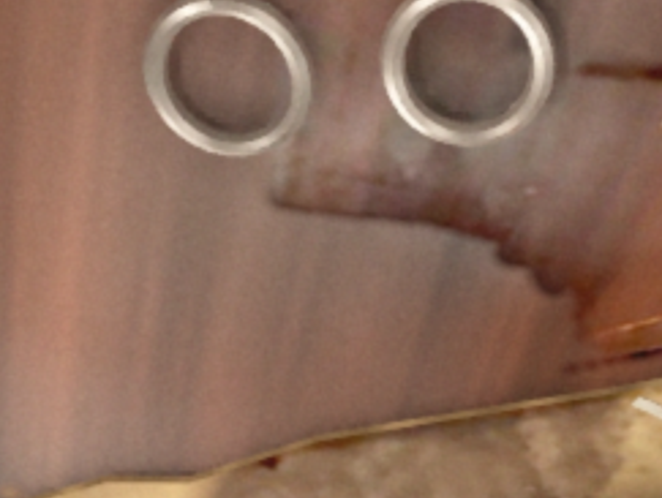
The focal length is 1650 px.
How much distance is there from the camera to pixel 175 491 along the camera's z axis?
31.9cm

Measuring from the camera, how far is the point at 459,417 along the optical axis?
0.985ft

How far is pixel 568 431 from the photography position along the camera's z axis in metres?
0.300

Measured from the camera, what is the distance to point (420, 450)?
306 millimetres

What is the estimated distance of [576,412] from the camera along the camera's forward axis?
0.973 feet

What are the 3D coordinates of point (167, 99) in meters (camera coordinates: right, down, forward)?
(-0.025, -0.023, 0.248)

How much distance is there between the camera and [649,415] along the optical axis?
0.971 ft

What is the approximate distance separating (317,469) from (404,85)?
0.096 meters

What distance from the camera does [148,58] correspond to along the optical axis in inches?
9.57

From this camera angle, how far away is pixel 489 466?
0.309 metres

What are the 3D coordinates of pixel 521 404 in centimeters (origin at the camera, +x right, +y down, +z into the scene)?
(3.4, 2.8, 29.8)

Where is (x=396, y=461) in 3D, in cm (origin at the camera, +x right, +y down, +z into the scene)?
(1.2, 4.0, 30.9)

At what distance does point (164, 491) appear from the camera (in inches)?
12.57
